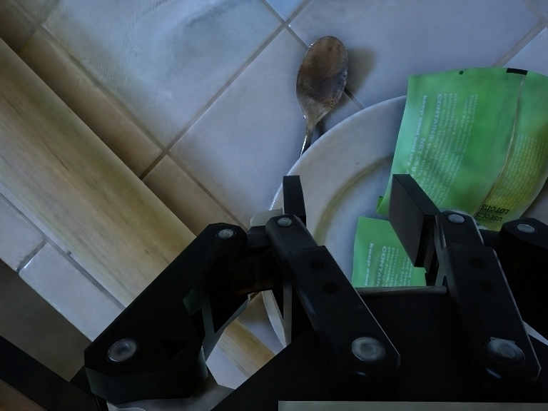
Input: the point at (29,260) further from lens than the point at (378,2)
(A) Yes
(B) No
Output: (A)
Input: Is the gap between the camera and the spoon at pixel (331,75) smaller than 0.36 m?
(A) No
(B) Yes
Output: (B)
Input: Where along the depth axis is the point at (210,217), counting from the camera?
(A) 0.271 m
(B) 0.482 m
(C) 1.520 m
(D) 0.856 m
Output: (A)
